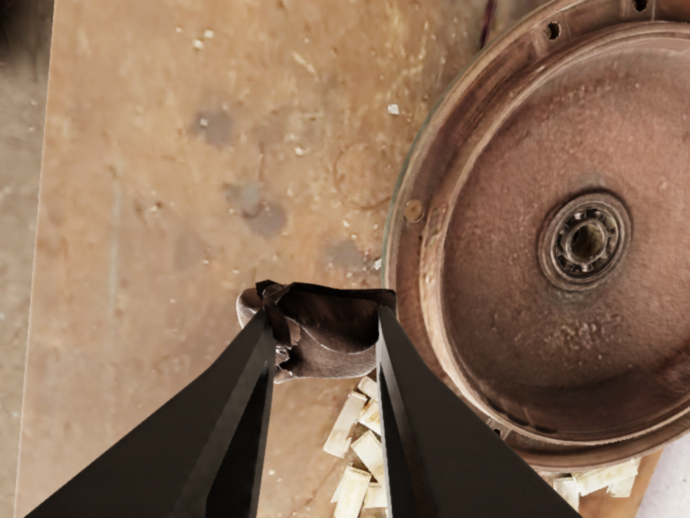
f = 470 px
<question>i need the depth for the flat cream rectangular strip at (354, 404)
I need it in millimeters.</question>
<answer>Approximately 226 mm.</answer>
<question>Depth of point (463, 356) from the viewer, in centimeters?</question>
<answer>20.0 cm.</answer>
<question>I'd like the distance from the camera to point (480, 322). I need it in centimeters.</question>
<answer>It's about 20.5 cm away.</answer>
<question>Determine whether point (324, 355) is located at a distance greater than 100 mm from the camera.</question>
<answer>yes</answer>
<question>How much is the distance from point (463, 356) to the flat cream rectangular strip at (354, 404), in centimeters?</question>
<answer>That's roughly 6.0 cm.</answer>
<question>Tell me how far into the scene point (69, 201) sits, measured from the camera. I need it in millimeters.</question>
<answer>I'd estimate 171 mm.</answer>
